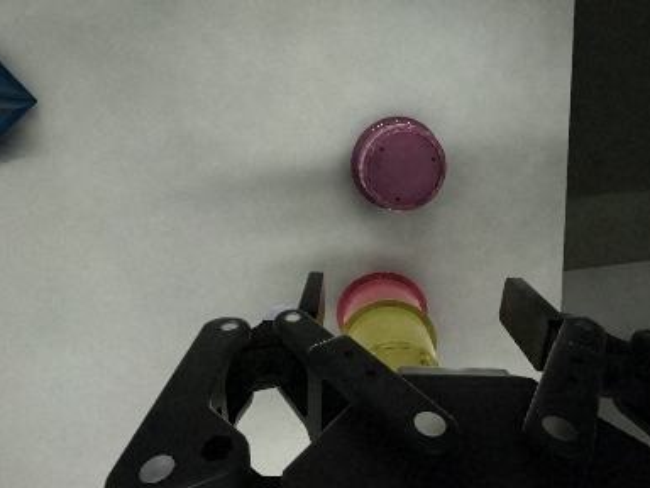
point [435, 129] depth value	23.8 cm
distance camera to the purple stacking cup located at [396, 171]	20.4 cm
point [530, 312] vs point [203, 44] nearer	point [530, 312]
